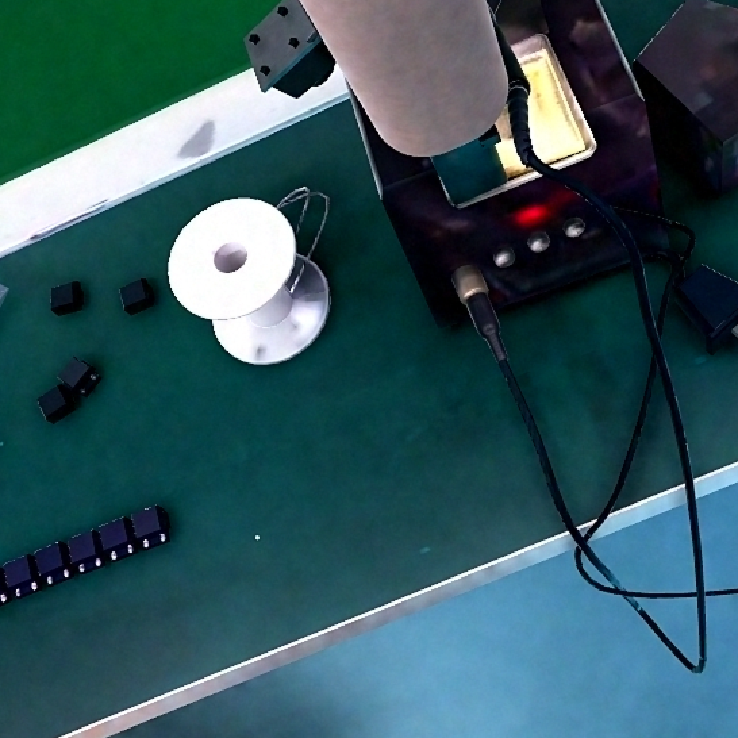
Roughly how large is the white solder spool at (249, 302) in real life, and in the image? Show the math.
True span: about 9.2 cm
Opposite edges: (248, 198), (251, 363)
Span in the image = sqrt((251 - 248)^2 + (363 - 198)^2) = 165 px
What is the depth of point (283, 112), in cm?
67.4
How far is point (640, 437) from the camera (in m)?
0.549
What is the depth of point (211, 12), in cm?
72.6
